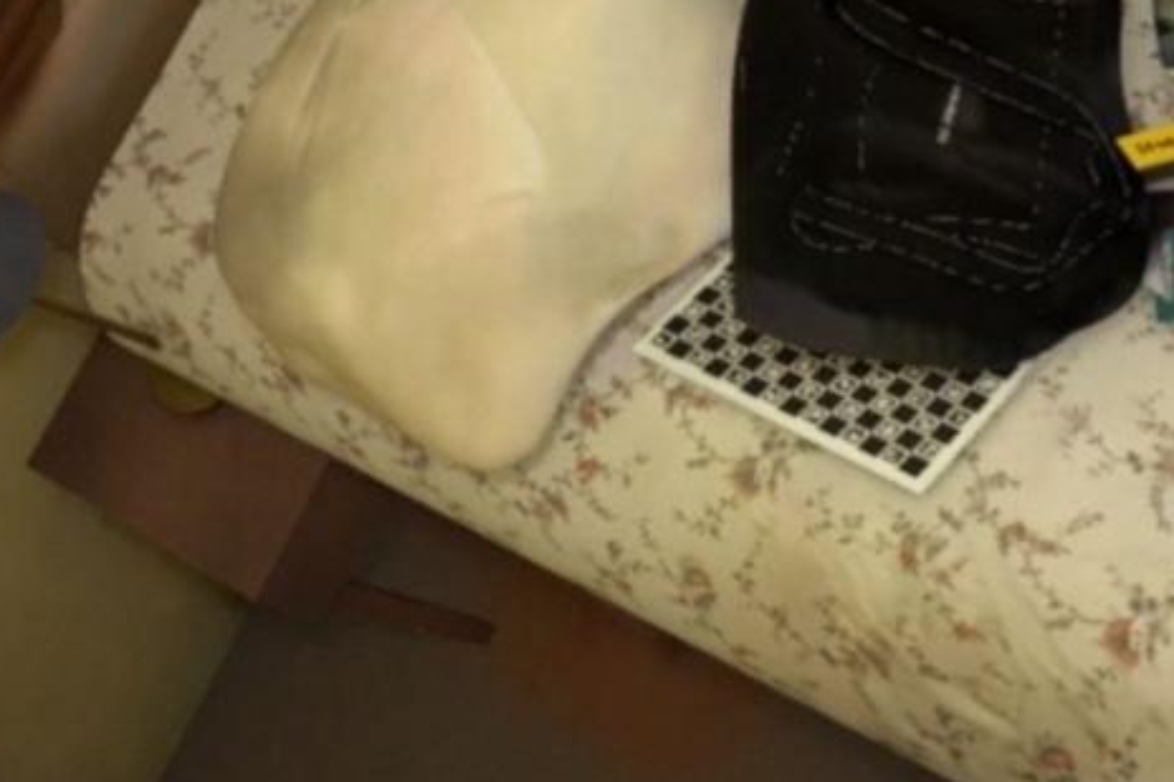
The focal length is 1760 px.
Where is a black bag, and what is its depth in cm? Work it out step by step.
Pixel: (955, 34)
Edges: (731, 94), (1122, 94)
Apparent span = 1122 - 731 = 391 px
Physical span ≈ 35.3 cm
Distance from the camera = focal length * physical span / apparent span = 1760 * 35.3 / 391 = 158.9 cm
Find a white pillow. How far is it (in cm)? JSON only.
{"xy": [479, 274], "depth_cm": 155.3}
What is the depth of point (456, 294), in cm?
156.2
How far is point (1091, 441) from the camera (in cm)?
151.1
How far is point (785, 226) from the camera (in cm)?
148.1
